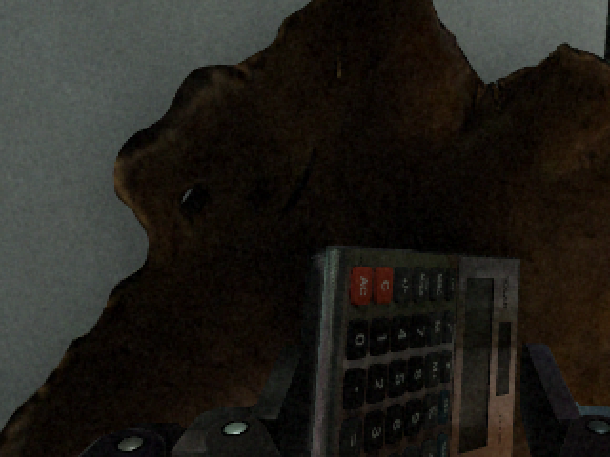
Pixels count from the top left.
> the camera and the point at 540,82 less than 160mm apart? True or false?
false
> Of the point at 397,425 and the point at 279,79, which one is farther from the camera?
Measured from the camera, the farther of the point at 279,79 and the point at 397,425 is the point at 397,425.
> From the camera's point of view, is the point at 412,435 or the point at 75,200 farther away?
Ranking the point at 75,200 and the point at 412,435 by depth, the farther comes out as the point at 412,435.
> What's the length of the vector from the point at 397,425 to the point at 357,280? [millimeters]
The distance separating the point at 397,425 and the point at 357,280 is roughly 65mm.
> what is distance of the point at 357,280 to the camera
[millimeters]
The camera sees the point at 357,280 at a depth of 230mm.
